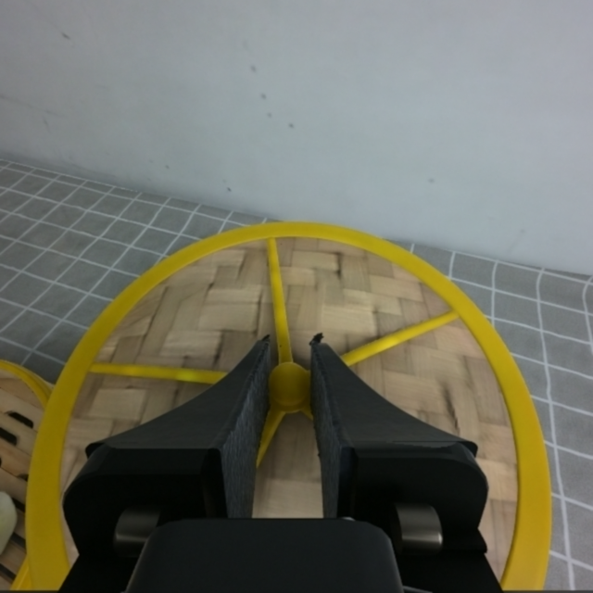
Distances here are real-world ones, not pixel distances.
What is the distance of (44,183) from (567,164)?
0.635 m

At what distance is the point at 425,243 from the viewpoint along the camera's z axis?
14.88 inches

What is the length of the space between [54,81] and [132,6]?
16.2 cm

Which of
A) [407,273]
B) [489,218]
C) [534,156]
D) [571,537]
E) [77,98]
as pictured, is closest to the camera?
[407,273]

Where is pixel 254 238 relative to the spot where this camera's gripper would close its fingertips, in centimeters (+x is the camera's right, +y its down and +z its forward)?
(-2.3, -5.9, 6.5)

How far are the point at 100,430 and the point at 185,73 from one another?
32.9 centimetres

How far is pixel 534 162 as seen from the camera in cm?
27.3

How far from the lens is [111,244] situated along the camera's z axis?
0.394m

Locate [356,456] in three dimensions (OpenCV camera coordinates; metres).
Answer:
(0.009, 0.025, 0.048)

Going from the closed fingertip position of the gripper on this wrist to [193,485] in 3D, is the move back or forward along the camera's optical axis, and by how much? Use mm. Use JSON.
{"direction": "back", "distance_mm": 75}

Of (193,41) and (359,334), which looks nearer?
(359,334)

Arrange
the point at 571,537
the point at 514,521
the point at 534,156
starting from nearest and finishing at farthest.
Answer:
the point at 514,521
the point at 571,537
the point at 534,156

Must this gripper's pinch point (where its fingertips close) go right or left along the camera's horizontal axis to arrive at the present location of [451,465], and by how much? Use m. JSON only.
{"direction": "right", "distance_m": 0.026}

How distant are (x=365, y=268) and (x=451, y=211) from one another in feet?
0.726

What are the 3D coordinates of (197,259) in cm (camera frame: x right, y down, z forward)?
(-5.6, -2.1, 17.9)

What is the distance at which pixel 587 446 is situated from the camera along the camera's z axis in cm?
26.1

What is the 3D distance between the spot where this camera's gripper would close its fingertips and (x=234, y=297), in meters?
0.050

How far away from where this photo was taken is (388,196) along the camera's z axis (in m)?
0.345

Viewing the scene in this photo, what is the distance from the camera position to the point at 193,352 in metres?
0.139

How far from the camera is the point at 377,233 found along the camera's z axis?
15.31 inches

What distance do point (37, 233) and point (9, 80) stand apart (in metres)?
0.186

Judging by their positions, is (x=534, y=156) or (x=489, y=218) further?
(x=489, y=218)

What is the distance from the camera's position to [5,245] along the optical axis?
0.393 m

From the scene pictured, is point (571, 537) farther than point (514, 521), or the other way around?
point (571, 537)

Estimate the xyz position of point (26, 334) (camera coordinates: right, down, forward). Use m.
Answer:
(-0.272, 0.038, 0.317)

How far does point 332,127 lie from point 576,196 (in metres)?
0.232

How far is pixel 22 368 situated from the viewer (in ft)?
0.775
